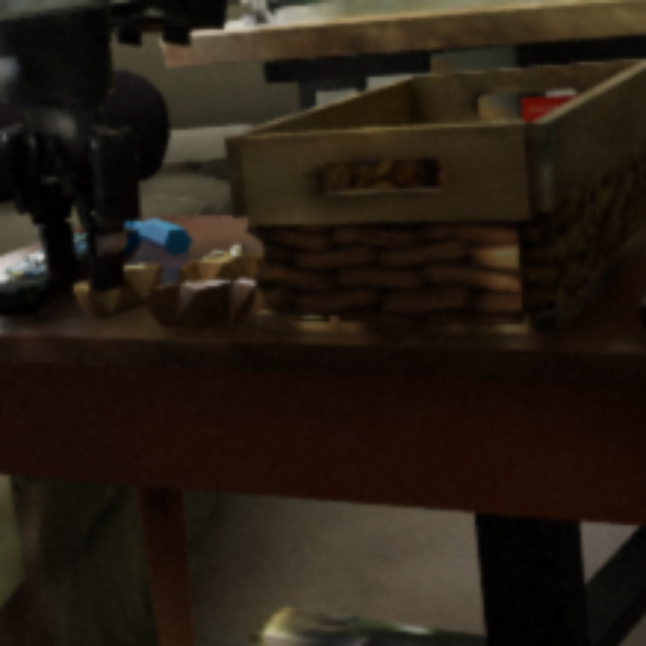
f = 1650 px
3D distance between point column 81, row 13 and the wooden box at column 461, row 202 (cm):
27.0
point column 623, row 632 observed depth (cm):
165.1
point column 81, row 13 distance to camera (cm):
101.3
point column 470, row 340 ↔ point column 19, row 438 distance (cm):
34.0
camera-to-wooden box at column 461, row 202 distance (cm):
93.2
